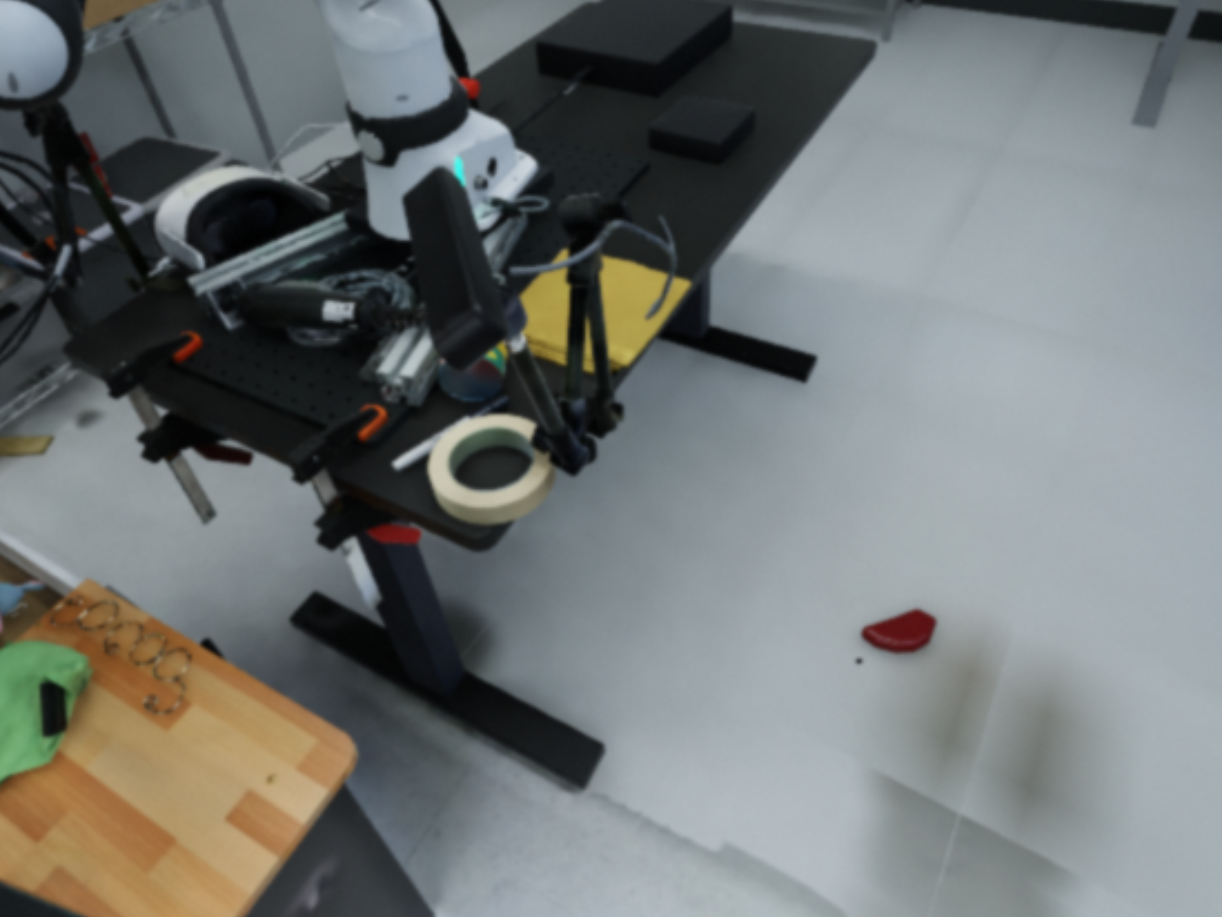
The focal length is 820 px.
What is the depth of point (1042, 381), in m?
1.838
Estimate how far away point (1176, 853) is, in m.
1.154
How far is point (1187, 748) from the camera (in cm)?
125.4
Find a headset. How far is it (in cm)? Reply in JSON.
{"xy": [194, 234], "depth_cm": 95.6}
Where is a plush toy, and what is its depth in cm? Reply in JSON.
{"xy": [3, 602], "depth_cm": 93.2}
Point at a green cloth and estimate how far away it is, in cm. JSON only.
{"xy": [25, 713], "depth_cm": 76.8}
